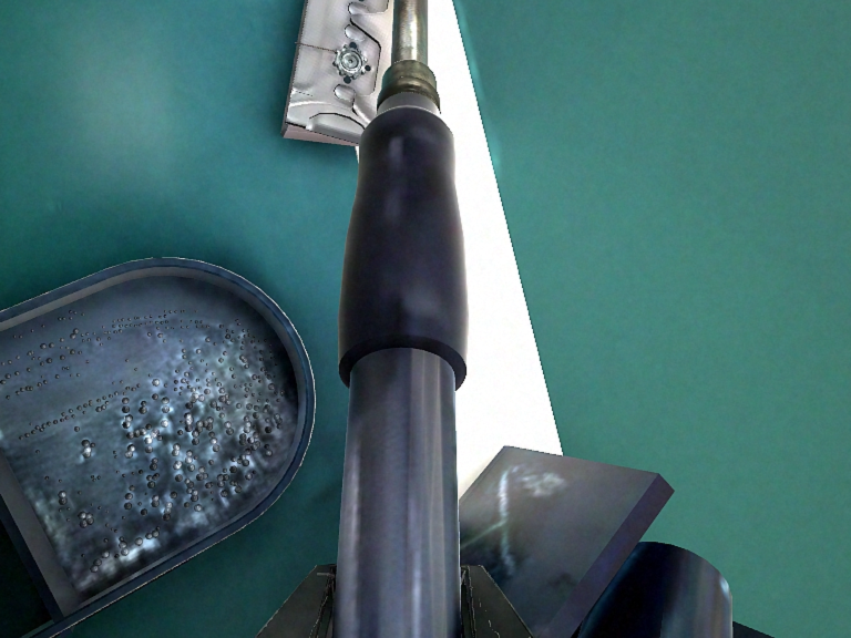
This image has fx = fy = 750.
The lateral shift required before the jaws line up with the dark scrap tray at (x=206, y=411) is 2.4 inches to the left.
Projected onto the approach axis, the distance from the fingertips to the dark scrap tray at (x=206, y=411) comes to 4.1 inches.
